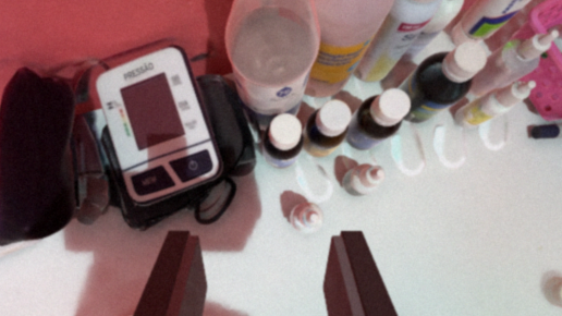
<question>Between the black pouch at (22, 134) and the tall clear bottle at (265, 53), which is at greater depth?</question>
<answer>Farther: the black pouch</answer>
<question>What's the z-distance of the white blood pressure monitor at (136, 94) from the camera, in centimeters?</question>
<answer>The depth is 28.7 centimeters.</answer>
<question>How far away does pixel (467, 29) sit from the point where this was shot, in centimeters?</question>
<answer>It's roughly 34.8 centimeters from the lens.</answer>
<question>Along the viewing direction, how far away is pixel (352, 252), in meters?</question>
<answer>Around 0.088 meters.</answer>
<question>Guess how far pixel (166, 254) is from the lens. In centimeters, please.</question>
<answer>Pixel (166, 254) sits about 8.4 centimeters away.</answer>
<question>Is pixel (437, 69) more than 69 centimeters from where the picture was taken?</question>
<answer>Nope</answer>
